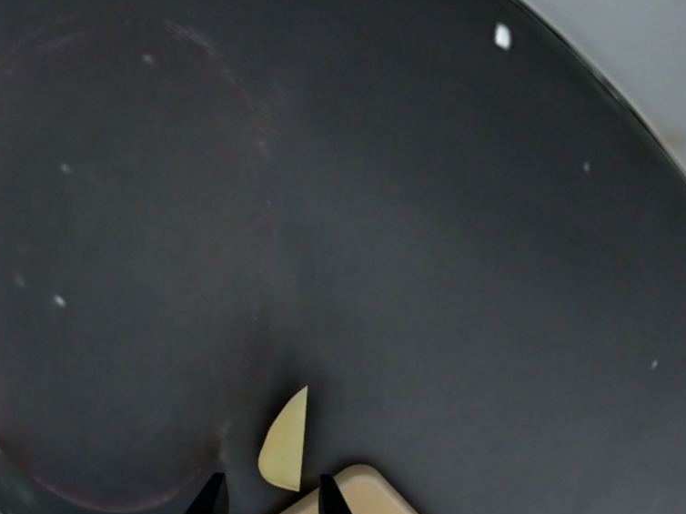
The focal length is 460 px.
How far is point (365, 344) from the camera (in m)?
0.178
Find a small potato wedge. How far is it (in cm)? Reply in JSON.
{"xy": [289, 446], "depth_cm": 17.3}
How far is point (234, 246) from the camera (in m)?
0.176
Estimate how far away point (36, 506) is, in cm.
18.3
